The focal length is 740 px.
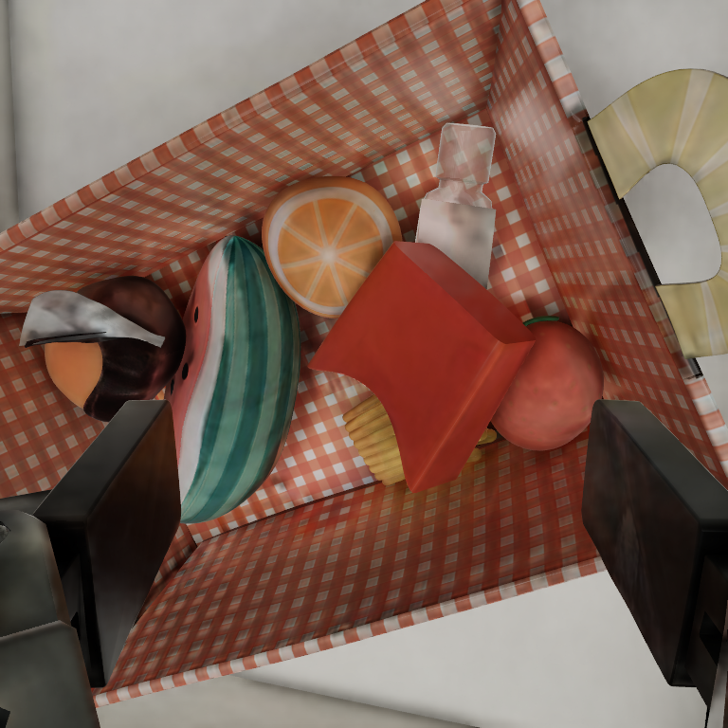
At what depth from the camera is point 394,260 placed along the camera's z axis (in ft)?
0.90

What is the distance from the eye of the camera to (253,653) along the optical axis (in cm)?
27.3

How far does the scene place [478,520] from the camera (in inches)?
11.08

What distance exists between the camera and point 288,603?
0.29 m

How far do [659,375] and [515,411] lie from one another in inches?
2.27

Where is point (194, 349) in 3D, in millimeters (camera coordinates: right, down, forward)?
(-71, -6, 311)

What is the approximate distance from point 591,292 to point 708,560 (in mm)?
195

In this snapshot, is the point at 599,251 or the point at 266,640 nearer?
the point at 599,251

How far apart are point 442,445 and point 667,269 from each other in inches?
4.94

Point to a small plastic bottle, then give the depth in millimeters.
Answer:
(462,201), 290 millimeters

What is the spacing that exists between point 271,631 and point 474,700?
145mm

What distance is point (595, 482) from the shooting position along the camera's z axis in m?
0.11

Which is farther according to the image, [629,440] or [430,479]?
[430,479]

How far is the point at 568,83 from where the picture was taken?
209 mm

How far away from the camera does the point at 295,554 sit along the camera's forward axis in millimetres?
320

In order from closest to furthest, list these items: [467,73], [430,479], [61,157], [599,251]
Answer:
[599,251], [467,73], [430,479], [61,157]

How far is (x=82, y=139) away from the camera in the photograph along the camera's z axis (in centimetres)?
35.3

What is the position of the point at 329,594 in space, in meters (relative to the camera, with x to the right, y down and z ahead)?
(-0.013, 0.088, 0.284)
